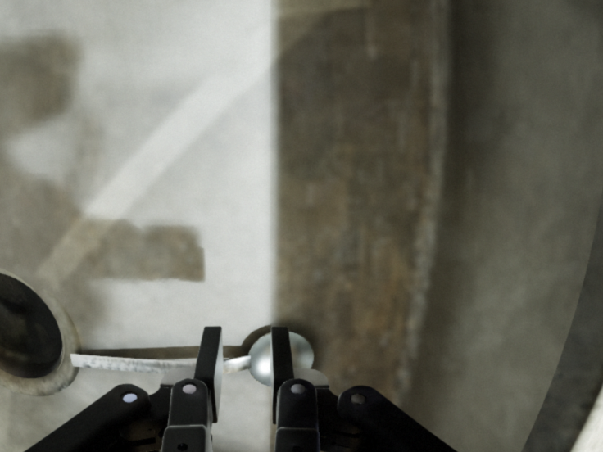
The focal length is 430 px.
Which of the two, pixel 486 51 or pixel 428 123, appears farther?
pixel 428 123

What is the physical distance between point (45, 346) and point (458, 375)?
281 millimetres

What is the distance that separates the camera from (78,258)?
22.9 cm

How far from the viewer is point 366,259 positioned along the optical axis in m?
0.244

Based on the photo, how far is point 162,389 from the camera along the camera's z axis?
13.3 centimetres

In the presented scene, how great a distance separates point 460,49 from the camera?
0.190 meters

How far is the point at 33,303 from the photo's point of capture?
26.6 centimetres

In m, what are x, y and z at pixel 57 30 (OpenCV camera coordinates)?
(-0.127, -0.105, 0.185)

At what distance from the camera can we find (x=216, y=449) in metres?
0.285

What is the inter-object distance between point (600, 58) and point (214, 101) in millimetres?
173

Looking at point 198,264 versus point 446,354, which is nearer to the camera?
point 446,354

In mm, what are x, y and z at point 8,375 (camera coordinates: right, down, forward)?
(-215, 114, 253)

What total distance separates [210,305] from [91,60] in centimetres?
15.4

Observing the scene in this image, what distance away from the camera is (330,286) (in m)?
0.248

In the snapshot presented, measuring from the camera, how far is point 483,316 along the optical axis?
0.586 feet

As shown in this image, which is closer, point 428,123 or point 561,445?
point 561,445

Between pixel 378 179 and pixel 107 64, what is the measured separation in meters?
0.157
